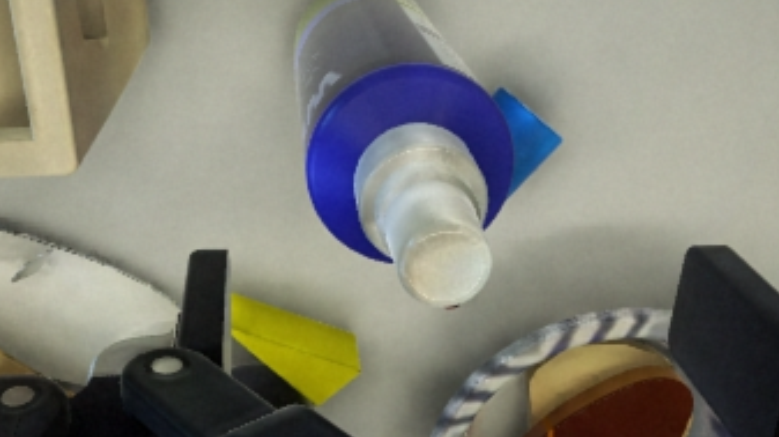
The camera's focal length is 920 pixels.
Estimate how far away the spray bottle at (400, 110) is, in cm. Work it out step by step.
Actual span ~ 4.3 cm
Endpoints: (303, 144), (479, 83)
Span in pixels = sqrt((479 - 303)**2 + (144 - 83)**2) = 186 px
Depth = focal length * actual span / span in pixels = 920 * 4.3 / 186 = 21.3 cm
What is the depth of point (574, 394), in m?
0.395
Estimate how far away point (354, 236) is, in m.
0.224
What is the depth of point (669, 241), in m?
0.376
